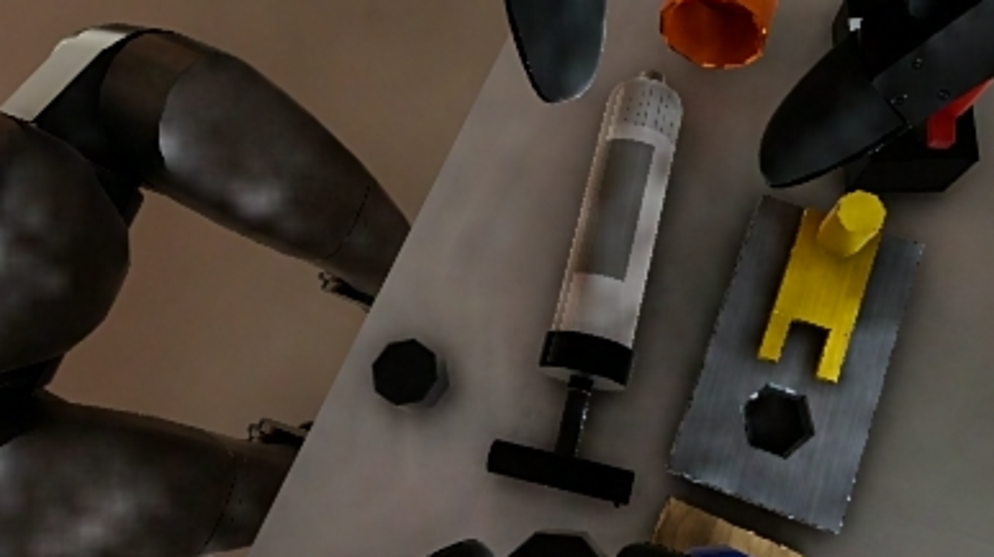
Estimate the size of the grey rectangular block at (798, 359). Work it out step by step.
Actual size ≈ 12.8 cm
Edges: (751, 502), (855, 190)
Size in the image = √((855 − 751)² + (502 − 190)²) = 329 px
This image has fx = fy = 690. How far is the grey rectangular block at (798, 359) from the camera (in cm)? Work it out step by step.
Distance from the camera = focal length × actual size ÷ size in the image = 690 × 12.8 ÷ 329 = 26.8 cm
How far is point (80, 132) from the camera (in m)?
0.376
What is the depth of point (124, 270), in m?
0.398
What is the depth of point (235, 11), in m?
1.244
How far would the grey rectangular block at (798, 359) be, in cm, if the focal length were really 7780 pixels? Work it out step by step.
Distance from the camera = focal length × actual size ÷ size in the image = 7780 × 12.8 ÷ 329 = 302.7 cm
